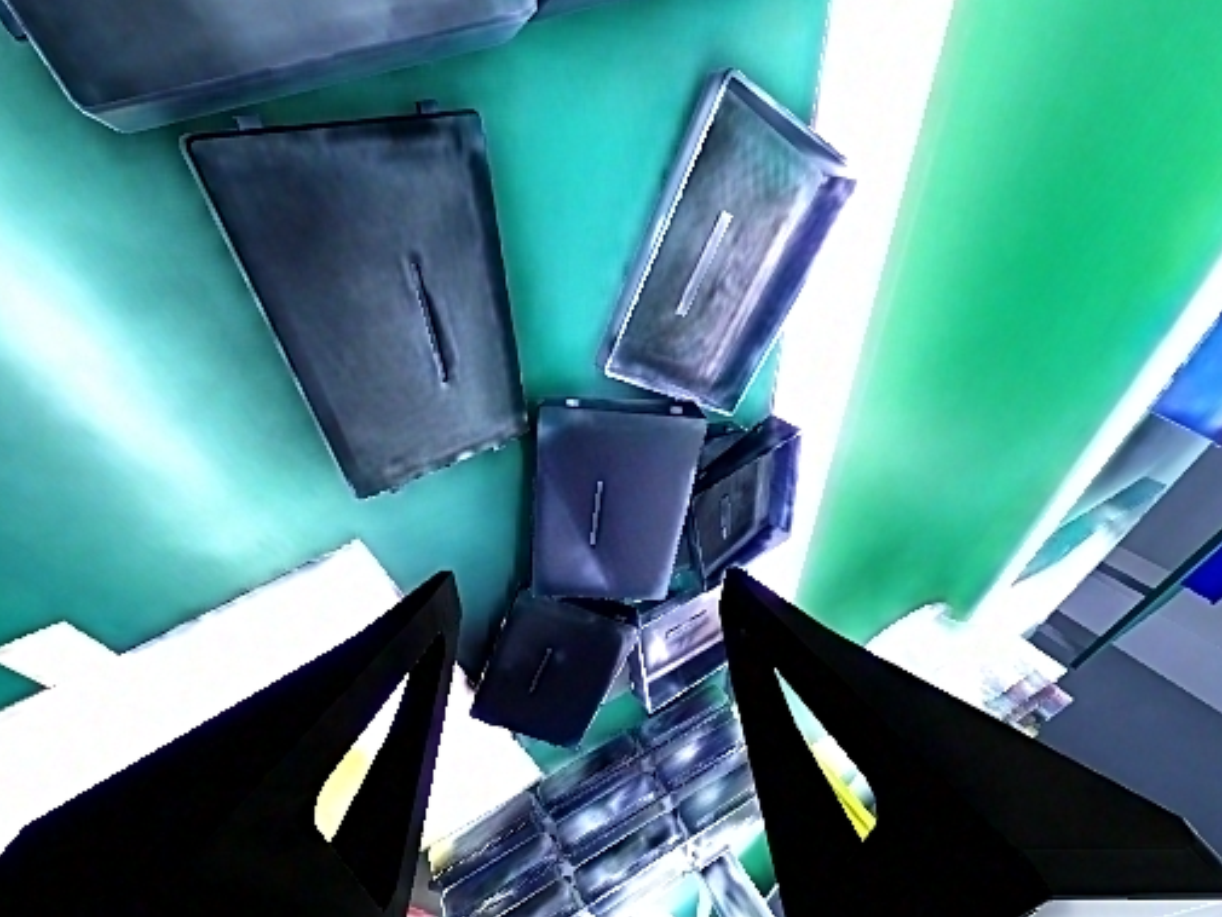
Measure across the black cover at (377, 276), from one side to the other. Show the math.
True size ≈ 5.6 cm
Edges: (266, 323), (498, 226)
Apparent size = √((498 − 266)² + (323 − 226)²) = 251 px
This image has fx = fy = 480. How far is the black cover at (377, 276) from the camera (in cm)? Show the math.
Distance = focal length × true size / apparent size = 480 × 5.6 / 251 = 10.7 cm
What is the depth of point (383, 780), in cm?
9.2
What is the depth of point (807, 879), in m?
0.08
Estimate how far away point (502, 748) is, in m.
0.28
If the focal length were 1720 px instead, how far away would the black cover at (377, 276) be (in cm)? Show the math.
Distance = focal length × true size / apparent size = 1720 × 5.6 / 251 = 38.4 cm
